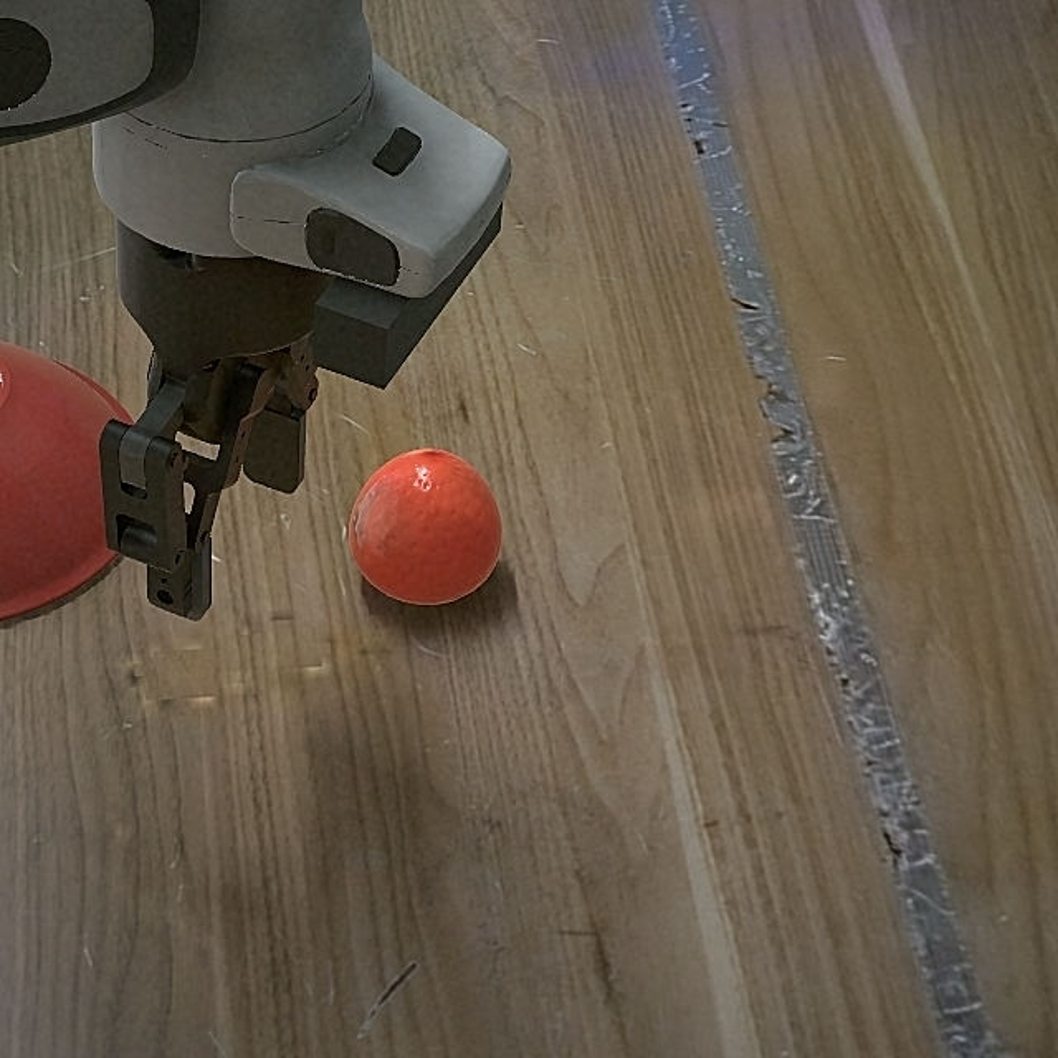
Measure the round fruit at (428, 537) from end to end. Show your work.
Physical size ≈ 6.0 cm
Edges: (390, 460), (459, 598)
Size in pixels = √((459 − 390)² + (598 − 460)²) = 154 px
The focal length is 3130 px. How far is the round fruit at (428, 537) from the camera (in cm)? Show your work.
Depth = focal length × physical size ÷ size in pixels = 3130 × 6.0 ÷ 154 = 121.9 cm
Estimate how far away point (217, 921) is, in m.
1.11
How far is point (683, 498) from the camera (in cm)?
128.2
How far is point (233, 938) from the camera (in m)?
1.11
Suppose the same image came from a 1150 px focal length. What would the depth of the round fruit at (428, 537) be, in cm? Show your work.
Depth = focal length × physical size ÷ size in pixels = 1150 × 6.0 ÷ 154 = 44.8 cm
